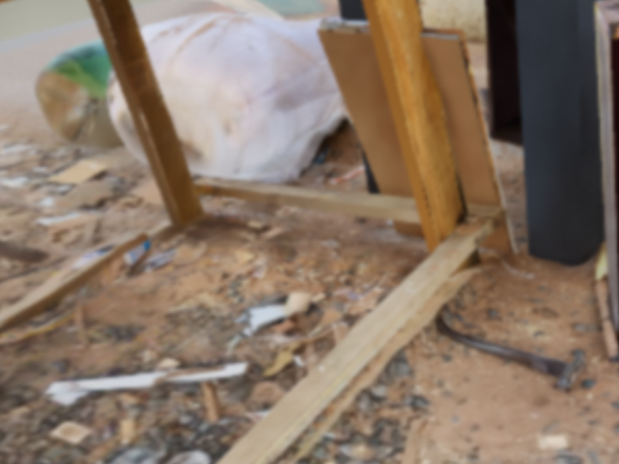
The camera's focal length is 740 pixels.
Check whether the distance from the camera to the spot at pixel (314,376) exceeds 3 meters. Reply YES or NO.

NO

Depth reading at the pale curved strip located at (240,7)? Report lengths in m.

about 2.72 meters

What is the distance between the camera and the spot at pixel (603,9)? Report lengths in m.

about 1.21 meters

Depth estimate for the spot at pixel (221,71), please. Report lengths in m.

about 2.21 meters

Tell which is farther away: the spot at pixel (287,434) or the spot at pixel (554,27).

the spot at pixel (554,27)

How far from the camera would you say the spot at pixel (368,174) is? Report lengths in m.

about 2.03 meters

